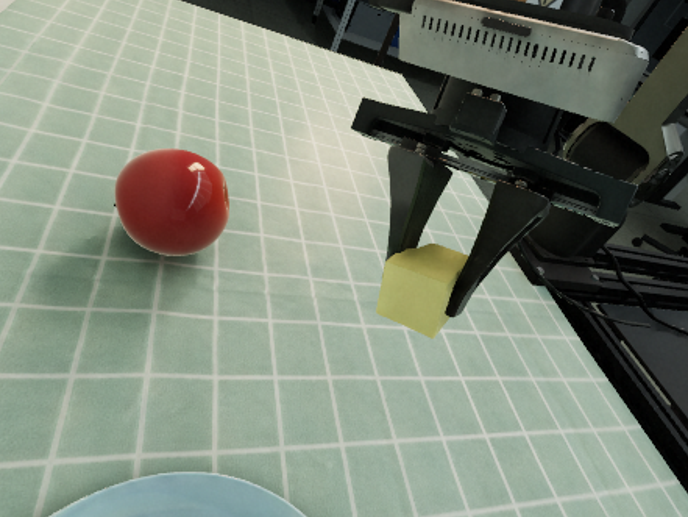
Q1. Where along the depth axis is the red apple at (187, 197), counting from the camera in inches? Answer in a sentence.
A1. Measured from the camera, the red apple at (187, 197) is 12.0 inches away.

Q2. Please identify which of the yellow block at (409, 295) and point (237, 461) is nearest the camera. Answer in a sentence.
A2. Between the yellow block at (409, 295) and point (237, 461), the lens is nearest to the yellow block at (409, 295).

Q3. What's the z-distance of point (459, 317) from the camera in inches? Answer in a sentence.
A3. Relative to the camera, point (459, 317) sits at a depth of 16.7 inches.

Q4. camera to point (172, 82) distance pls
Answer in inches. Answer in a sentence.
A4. Measured from the camera, point (172, 82) is 21.2 inches away.

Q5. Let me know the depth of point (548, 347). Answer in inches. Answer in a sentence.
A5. Measured from the camera, point (548, 347) is 17.3 inches away.

